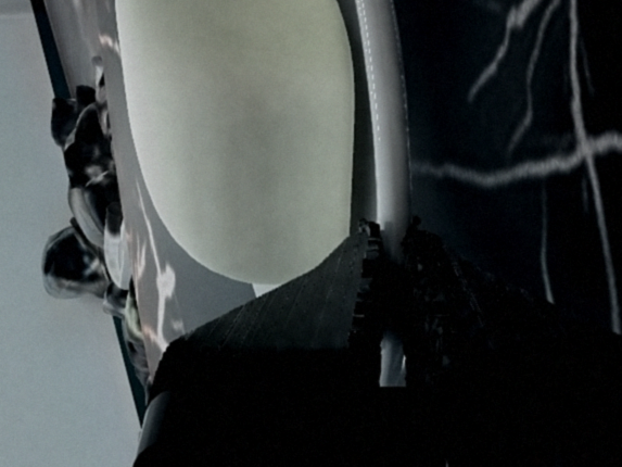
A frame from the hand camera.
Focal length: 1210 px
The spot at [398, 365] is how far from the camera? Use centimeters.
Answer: About 20.5cm
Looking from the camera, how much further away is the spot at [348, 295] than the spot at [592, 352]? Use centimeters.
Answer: About 2.6cm
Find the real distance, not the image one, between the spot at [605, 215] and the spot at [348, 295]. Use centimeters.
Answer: About 7.6cm
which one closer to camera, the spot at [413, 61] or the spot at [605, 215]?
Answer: The spot at [605, 215]
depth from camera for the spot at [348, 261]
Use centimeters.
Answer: About 16.9cm
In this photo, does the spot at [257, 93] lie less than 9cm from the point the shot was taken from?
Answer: No
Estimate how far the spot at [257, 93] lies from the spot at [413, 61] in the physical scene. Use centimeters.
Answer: About 8.1cm
